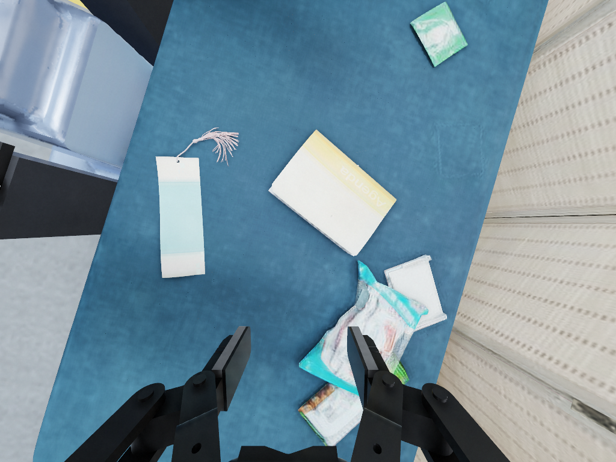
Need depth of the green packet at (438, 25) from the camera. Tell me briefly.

Seen from the camera, the green packet at (438, 25) lies at a depth of 365 mm.

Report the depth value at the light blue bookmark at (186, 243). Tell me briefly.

The estimated depth of the light blue bookmark at (186, 243) from the camera is 325 mm.

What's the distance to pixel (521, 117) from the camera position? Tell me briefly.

From where the picture was taken, pixel (521, 117) is about 559 mm away.

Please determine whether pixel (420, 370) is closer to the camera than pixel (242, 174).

No.

